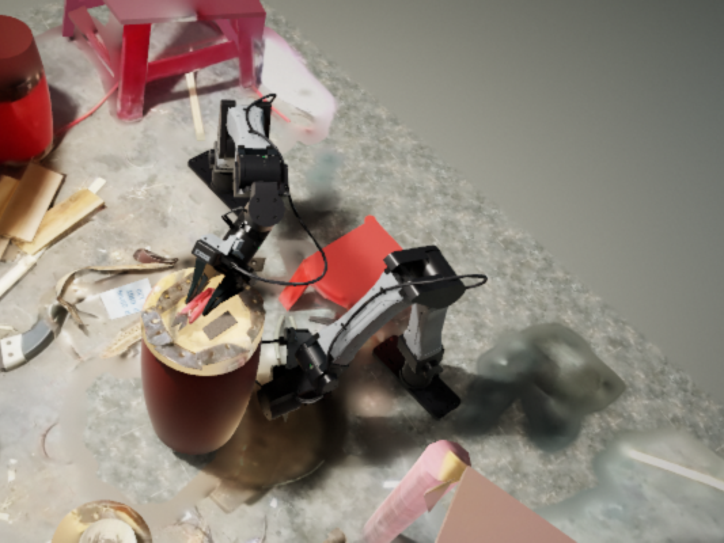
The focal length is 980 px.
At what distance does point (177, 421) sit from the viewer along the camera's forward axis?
5.434 feet

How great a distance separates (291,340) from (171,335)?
0.320 m

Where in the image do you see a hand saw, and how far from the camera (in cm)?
(45,334), 185.7 cm

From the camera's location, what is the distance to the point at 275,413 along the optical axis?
66.40 inches

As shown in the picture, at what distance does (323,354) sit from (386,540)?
0.342 meters

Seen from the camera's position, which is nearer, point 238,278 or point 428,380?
point 238,278

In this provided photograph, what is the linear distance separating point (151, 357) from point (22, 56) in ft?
2.414

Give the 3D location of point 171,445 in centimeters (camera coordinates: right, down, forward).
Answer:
(-34.4, 31.6, 176.7)

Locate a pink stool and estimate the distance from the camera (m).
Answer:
(247, 35), 2.187 m

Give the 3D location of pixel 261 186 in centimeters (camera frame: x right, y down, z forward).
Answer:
(-15.4, -13.0, 149.7)

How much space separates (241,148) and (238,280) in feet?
0.740

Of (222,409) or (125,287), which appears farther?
(125,287)

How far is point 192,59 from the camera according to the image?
7.384ft

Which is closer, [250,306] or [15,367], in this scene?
[250,306]

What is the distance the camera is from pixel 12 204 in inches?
79.42

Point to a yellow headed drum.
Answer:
[220, 379]

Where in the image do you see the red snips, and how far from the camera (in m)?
(192, 307), 1.550 m

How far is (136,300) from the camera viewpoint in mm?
1964

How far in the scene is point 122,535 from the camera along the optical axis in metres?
1.461

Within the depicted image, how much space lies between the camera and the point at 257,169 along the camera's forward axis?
1568mm

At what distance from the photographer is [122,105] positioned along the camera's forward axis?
2.212 m
